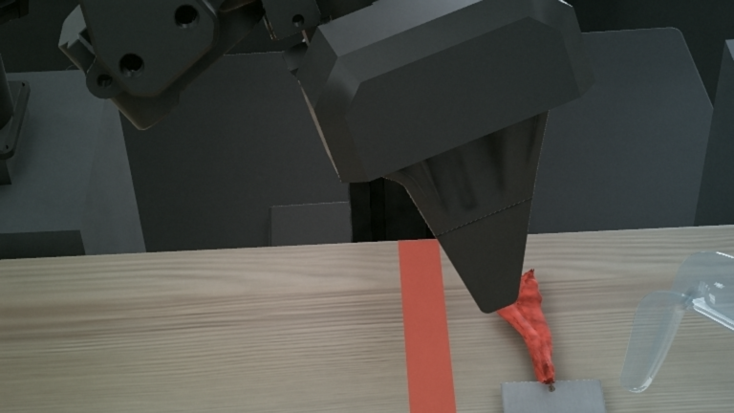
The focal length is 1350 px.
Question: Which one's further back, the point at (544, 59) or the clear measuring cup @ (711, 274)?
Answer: The clear measuring cup @ (711, 274).

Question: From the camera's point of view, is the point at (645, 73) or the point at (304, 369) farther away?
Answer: The point at (645, 73).

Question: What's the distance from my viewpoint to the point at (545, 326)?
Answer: 61.1 centimetres.

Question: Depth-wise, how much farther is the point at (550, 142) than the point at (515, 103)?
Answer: 79.6 centimetres.

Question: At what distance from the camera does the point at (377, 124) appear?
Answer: 29.2 centimetres.

